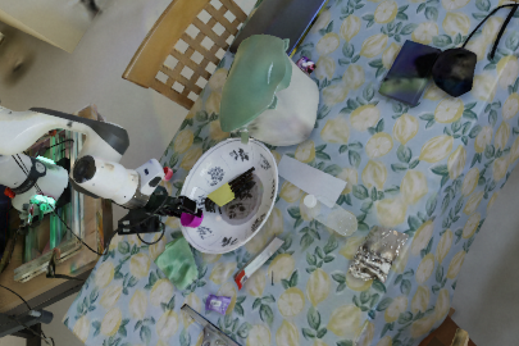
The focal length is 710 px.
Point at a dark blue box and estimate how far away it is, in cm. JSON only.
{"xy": [417, 71], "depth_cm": 185.3}
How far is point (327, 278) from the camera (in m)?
1.745
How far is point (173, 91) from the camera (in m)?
2.269
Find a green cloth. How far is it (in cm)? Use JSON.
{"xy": [173, 254], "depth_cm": 200.2}
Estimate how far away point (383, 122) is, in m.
1.866
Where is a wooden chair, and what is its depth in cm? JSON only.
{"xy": [172, 28], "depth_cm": 224.0}
